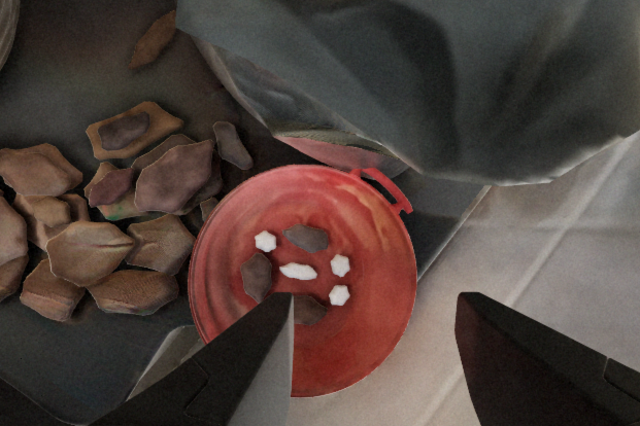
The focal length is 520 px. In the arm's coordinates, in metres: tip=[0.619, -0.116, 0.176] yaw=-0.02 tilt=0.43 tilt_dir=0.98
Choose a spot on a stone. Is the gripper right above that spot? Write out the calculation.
Stone: at (261, 278)
Where the gripper would land: (250, 253)
Error right in the image ≈ 0.006 m
Error up in the image ≈ -0.015 m
Image right, in the arm's axes = (cos(yaw), sin(yaw)) = (cos(-0.02), sin(-0.02)) = (1.000, -0.020)
Image up, in the arm's axes = (-sin(yaw), cos(yaw)) = (0.020, 1.000)
Move = error right · image right + error up · image up = 0.006 · (1.000, -0.020) + (-0.015) · (0.020, 1.000) = (0.006, -0.015) m
New position = tip + move = (0.619, -0.116) + (0.006, -0.015) = (0.625, -0.131) m
Distance to move = √(0.006² + (-0.015)²) = 0.016 m
Lined up (within 0.02 m)? 0.016 < 0.02, so yes
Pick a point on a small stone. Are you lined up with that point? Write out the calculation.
Small stone: at (313, 243)
Where the gripper would land: (250, 253)
Error right in the image ≈ 0.041 m
Error up in the image ≈ 0.008 m
Image right, in the arm's axes = (cos(yaw), sin(yaw)) = (cos(-0.02), sin(-0.02)) = (1.000, -0.020)
Image up, in the arm's axes = (-sin(yaw), cos(yaw)) = (0.020, 1.000)
Move = error right · image right + error up · image up = 0.041 · (1.000, -0.020) + 0.008 · (0.020, 1.000) = (0.041, 0.007) m
New position = tip + move = (0.619, -0.116) + (0.041, 0.007) = (0.660, -0.109) m
Distance to move = √(0.041² + 0.007²) = 0.042 m
Lined up (within 0.02 m)? 0.042 ≥ 0.02, so no
